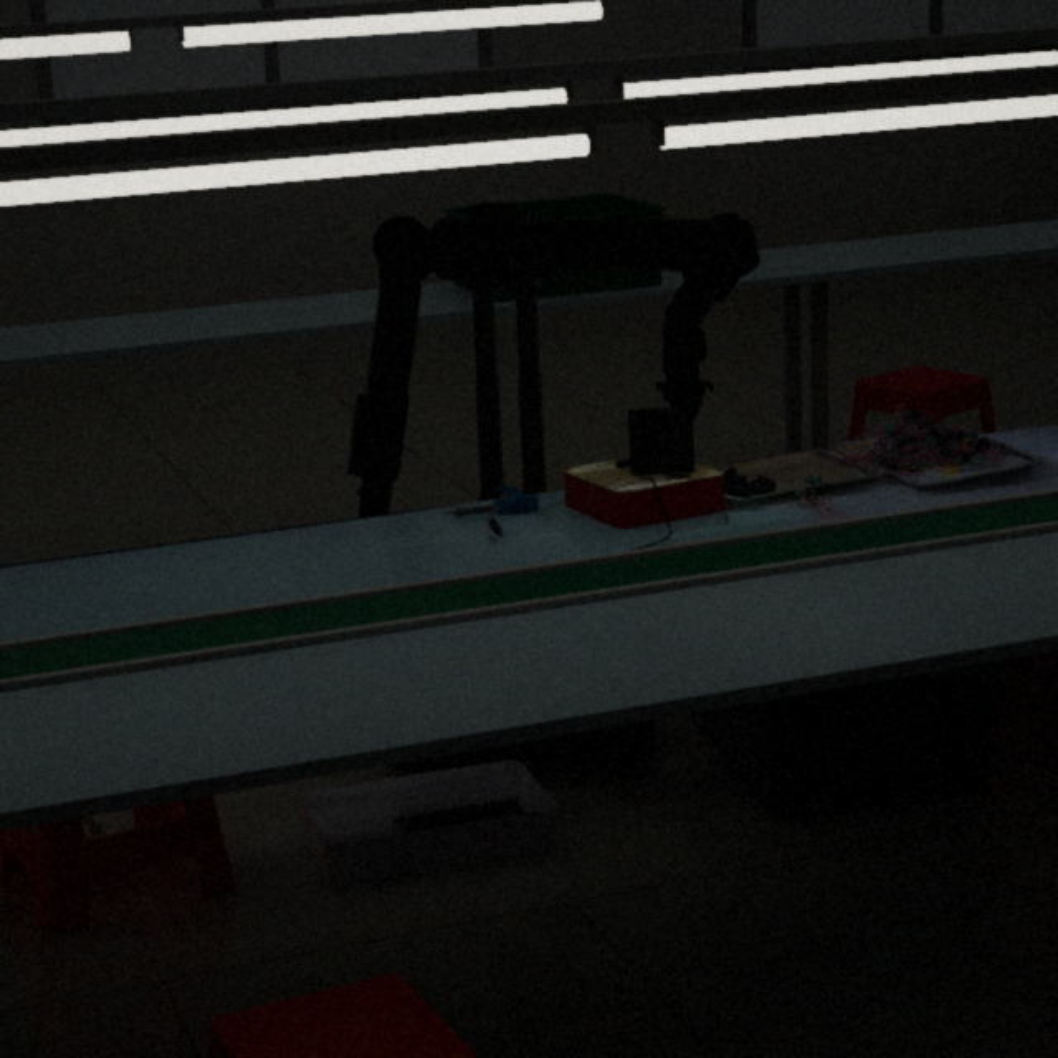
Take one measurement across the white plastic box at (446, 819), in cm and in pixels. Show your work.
True span: about 51.0 cm
Endpoints: (307, 840), (555, 803)
Apparent span = sqrt((555 - 307)^2 + (840 - 803)^2) = 251 px
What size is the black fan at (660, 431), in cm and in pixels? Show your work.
True span: about 12.9 cm
Endpoints: (659, 408), (663, 474)
Apparent span = sqrt((663 - 659)^2 + (474 - 408)^2) = 66 px
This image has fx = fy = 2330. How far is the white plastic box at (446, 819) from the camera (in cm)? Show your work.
Depth = focal length * true span / apparent span = 2330 * 51.0 / 251 = 473.4 cm
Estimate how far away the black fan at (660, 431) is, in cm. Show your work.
Depth = focal length * true span / apparent span = 2330 * 12.9 / 66 = 455.4 cm
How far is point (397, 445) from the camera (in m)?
4.812
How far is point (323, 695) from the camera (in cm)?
346.8
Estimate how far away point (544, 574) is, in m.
4.003
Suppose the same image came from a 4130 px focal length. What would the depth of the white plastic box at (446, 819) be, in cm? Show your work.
Depth = focal length * true span / apparent span = 4130 * 51.0 / 251 = 839.2 cm
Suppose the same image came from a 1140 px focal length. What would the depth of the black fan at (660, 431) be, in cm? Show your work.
Depth = focal length * true span / apparent span = 1140 * 12.9 / 66 = 222.8 cm
